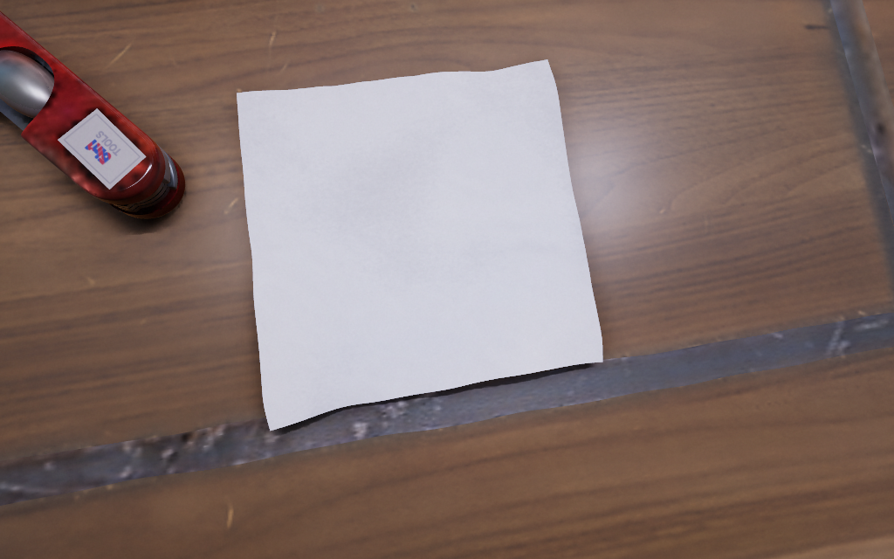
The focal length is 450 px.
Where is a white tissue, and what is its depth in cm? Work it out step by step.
Pixel: (423, 185)
Edge pixels: (252, 261), (580, 226)
Apparent size = √((580 - 252)² + (261 - 226)²) = 330 px
Physical size ≈ 14.9 cm
Depth = focal length × physical size / apparent size = 450 × 14.9 / 330 = 20.3 cm
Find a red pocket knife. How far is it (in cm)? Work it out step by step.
Pixel: (70, 115)
Edge pixels: (46, 158), (99, 95)
Apparent size = √((99 - 46)² + (158 - 95)²) = 82 px
Physical size ≈ 3.2 cm
Depth = focal length × physical size / apparent size = 450 × 3.2 / 82 = 17.6 cm
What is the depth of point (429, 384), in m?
0.19
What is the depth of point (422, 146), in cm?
21.4
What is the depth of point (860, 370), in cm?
21.9
